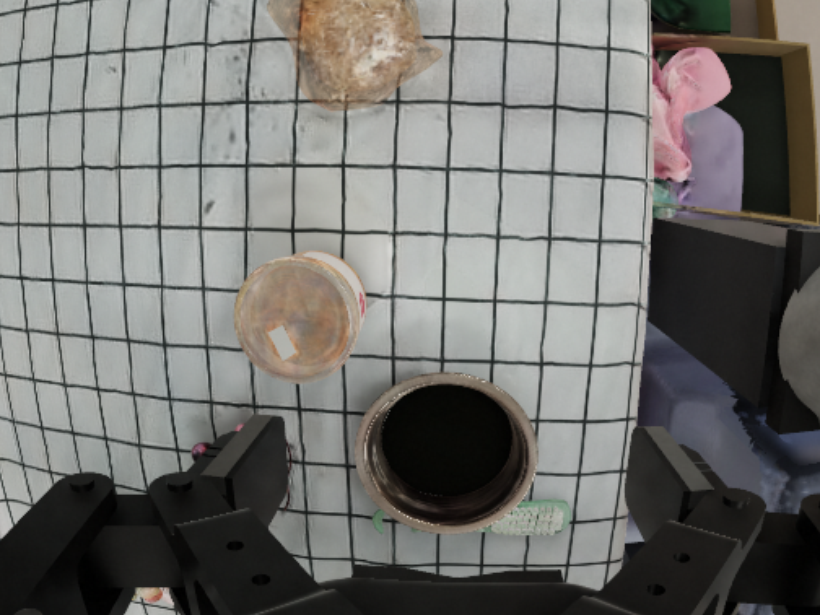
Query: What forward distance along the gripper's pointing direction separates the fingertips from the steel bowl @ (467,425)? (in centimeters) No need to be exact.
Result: 30
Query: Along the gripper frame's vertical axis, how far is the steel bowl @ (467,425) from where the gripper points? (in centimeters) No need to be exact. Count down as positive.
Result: 12
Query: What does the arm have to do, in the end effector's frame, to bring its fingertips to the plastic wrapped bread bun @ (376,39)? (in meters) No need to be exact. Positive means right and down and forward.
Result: (-0.06, -0.17, 0.27)
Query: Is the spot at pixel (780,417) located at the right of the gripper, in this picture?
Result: Yes
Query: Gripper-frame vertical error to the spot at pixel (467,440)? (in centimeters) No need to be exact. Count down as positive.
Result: 13
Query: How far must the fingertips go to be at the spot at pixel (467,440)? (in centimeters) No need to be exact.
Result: 32
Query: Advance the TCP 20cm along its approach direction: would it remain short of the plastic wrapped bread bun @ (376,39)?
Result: Yes
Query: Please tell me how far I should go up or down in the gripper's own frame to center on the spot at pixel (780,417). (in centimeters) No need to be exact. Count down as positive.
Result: 12
